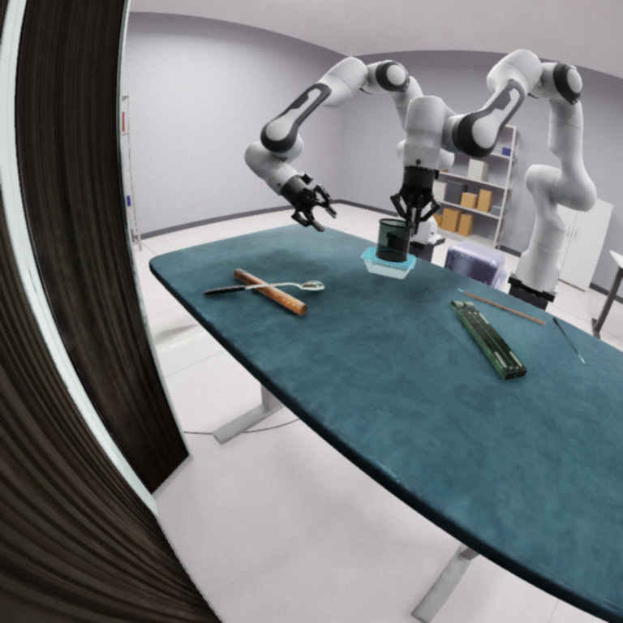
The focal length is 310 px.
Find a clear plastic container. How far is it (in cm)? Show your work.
Position in the image: (382, 271)
Opposite edges: (366, 266), (406, 274)
Size in the image = √((406 - 366)² + (274 - 266)²) = 41 px
Real size ≈ 10.9 cm
Distance from the camera = focal length · real size / size in the image = 310 · 10.9 / 41 = 82.4 cm
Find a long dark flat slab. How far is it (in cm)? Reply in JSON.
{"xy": [500, 352], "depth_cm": 50.0}
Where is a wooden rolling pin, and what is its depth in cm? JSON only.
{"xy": [288, 302], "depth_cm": 61.9}
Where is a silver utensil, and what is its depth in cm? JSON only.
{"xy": [313, 286], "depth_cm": 65.8}
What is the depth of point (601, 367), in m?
0.473
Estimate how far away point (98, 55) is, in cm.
35.2
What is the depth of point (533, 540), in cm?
21.0
